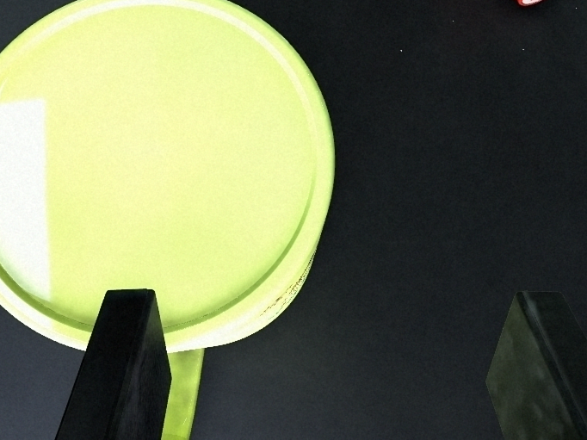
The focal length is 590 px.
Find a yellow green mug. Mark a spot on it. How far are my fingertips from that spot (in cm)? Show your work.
Where the fingertips would meet: at (330, 317), depth ≈ 9.3 cm
Yellow green mug: at (95, 105), depth ≈ 13.1 cm
Ahead = object depth - fingertip depth = 13.1 - 9.3 = 3.8 cm
Right of the fingertips ≈ -5.0 cm
Down from the fingertips ≈ -3.7 cm
Distance = sqrt(ahead^2 + right^2 + down^2) = sqrt(3.8^2 + (-5.0)^2 + (-3.7)^2) = 7.3 cm
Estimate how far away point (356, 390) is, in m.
0.204
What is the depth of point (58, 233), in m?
0.123
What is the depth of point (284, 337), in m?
0.209
